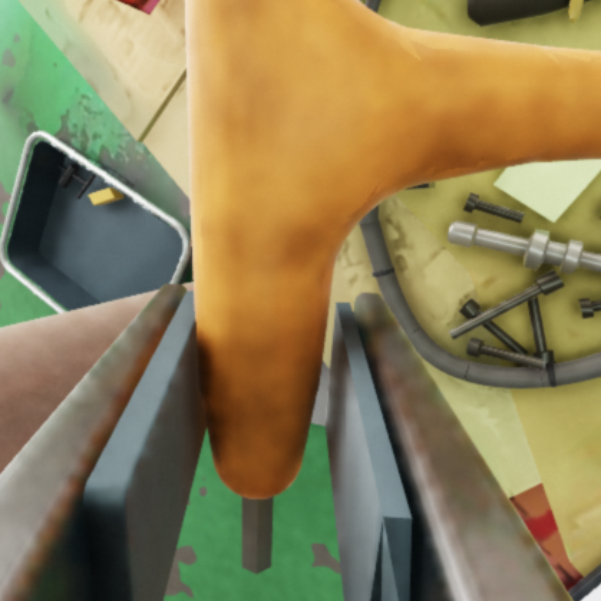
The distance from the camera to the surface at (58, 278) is 53.0 in.
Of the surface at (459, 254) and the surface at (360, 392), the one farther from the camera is the surface at (459, 254).
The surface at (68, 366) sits 18.0 in from the camera.
